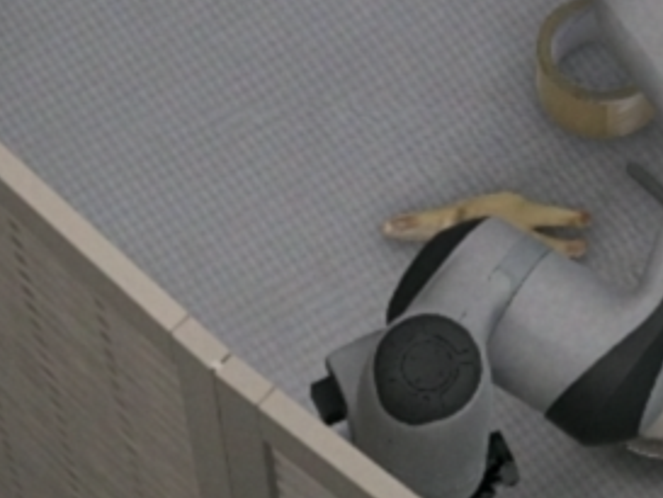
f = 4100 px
Question: How far is the yellow tape roll at x=552, y=86 from me, looking through this camera, in m?
Answer: About 3.1 m.

Question: How far is the surface at x=387, y=3 from me, looking through this camera, in m?
Answer: About 3.2 m.

Question: How far is the surface at x=426, y=319 from me, looking through this camera, in m?
Answer: About 2.6 m.

Question: How far is the surface at x=540, y=394 from me, looking through this camera, in m?
Answer: About 2.6 m.

Question: How far is the surface at x=537, y=334 from me, looking through this camera, in m?
Answer: About 2.6 m.

Question: How far is the surface at x=280, y=183 from me, looking through this camera, in m?
Answer: About 3.1 m.

Question: Under 1 m from the camera, the surface at x=217, y=234? Answer yes or no.
Answer: No.

